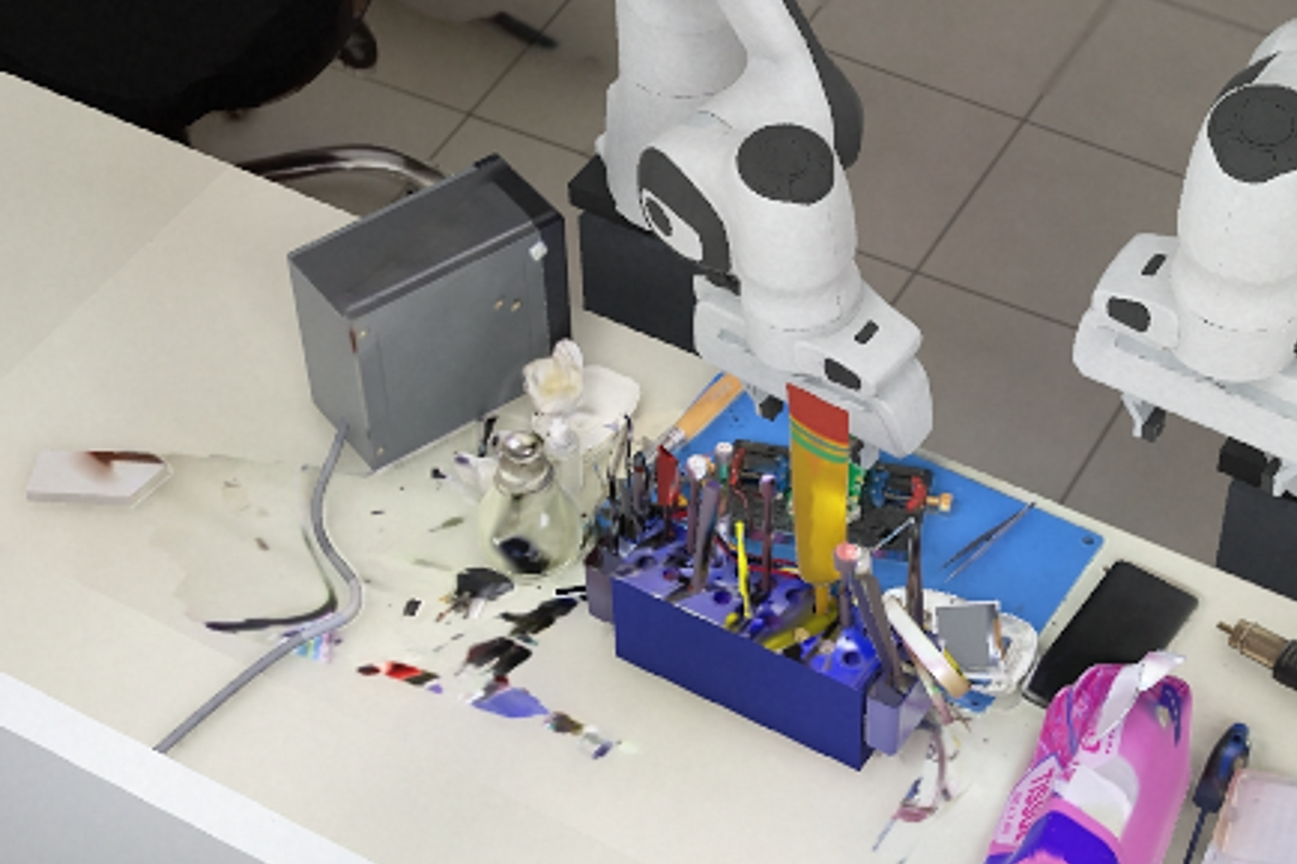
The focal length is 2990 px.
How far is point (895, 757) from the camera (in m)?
2.210
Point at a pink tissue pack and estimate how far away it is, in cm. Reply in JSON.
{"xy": [1065, 838], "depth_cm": 202.8}
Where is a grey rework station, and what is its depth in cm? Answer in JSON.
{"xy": [455, 336], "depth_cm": 235.0}
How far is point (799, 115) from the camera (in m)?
2.168
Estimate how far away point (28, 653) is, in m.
2.277
